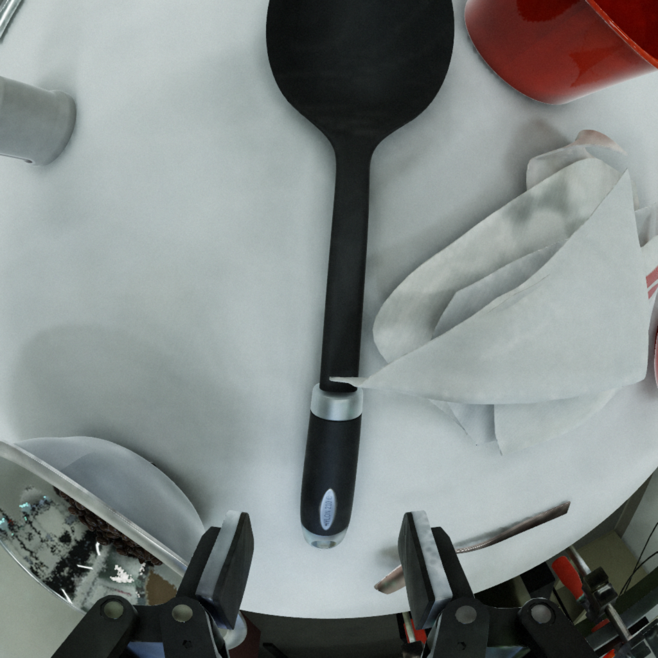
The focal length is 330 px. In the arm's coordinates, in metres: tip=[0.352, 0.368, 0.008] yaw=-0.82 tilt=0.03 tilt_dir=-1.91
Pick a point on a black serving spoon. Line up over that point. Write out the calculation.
Black serving spoon: at (361, 96)
Going straight down, the gripper lands at: (325, 455)
Error right in the picture ~ 0.016 m
Error up in the picture ~ 0.158 m
Picture right, in the arm's axes = (cos(yaw), sin(yaw)) = (cos(-0.82), sin(-0.82)) = (0.682, -0.731)
Picture up, in the arm's axes = (-sin(yaw), cos(yaw)) = (0.731, 0.682)
Move = error right * picture right + error up * picture up = 0.016 * (0.682, -0.731) + 0.158 * (0.731, 0.682) = (0.126, 0.096) m
Goal = tip + move = (0.352, 0.368) + (0.126, 0.096) = (0.478, 0.464) m
Length of the move = sqrt(0.126**2 + 0.096**2) = 0.158 m
Lined up before the move (within 0.02 m)? 0.158 >= 0.02, so no
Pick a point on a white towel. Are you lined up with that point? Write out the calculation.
White towel: at (473, 333)
Going straight down, the gripper lands at: (325, 455)
Error right in the picture ~ 0.046 m
Error up in the picture ~ 0.065 m
Picture right, in the arm's axes = (cos(yaw), sin(yaw)) = (cos(-0.82), sin(-0.82)) = (0.682, -0.731)
Picture up, in the arm's axes = (-sin(yaw), cos(yaw)) = (0.731, 0.682)
Move = error right * picture right + error up * picture up = 0.046 * (0.682, -0.731) + 0.065 * (0.731, 0.682) = (0.079, 0.011) m
Goal = tip + move = (0.352, 0.368) + (0.079, 0.011) = (0.431, 0.379) m
Length of the move = sqrt(0.079**2 + 0.011**2) = 0.080 m
Lined up (within 0.02 m)? 0.080 >= 0.02, so no
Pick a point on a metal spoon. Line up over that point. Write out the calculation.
Metal spoon: at (520, 528)
Going straight down, the gripper lands at: (325, 455)
Error right in the picture ~ 0.152 m
Error up in the picture ~ -0.111 m
Picture right, in the arm's axes = (cos(yaw), sin(yaw)) = (cos(-0.82), sin(-0.82)) = (0.682, -0.731)
Picture up, in the arm's axes = (-sin(yaw), cos(yaw)) = (0.731, 0.682)
Move = error right * picture right + error up * picture up = 0.152 * (0.682, -0.731) + (-0.111) * (0.731, 0.682) = (0.023, -0.187) m
Goal = tip + move = (0.352, 0.368) + (0.023, -0.187) = (0.375, 0.181) m
Length of the move = sqrt(0.023**2 + (-0.187)**2) = 0.188 m
Lined up before the move (within 0.02 m)? 0.188 >= 0.02, so no
